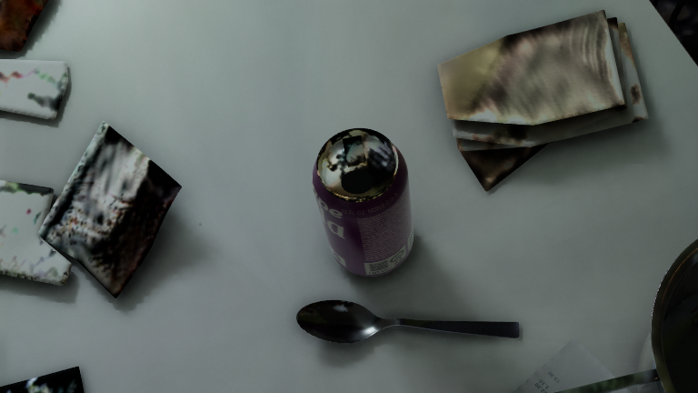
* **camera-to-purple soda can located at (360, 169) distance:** 0.586 m.
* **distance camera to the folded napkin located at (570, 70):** 0.725 m.
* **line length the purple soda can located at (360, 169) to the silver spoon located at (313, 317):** 0.133 m.
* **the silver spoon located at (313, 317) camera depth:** 0.655 m.
